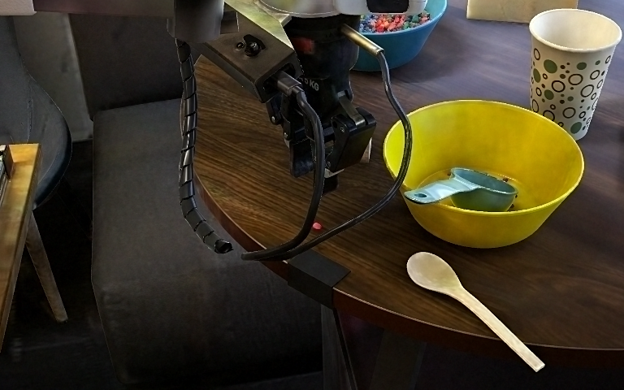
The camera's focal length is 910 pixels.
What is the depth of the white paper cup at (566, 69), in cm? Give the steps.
Physical size ≈ 7.6 cm
Edges: (531, 56), (603, 83)
Size in the image = √((603 − 531)² + (83 − 56)²) = 77 px
Depth = focal length × physical size ÷ size in the image = 910 × 7.6 ÷ 77 = 89.8 cm
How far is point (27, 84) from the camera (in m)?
2.03
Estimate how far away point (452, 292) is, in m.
0.76
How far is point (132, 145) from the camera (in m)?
2.13
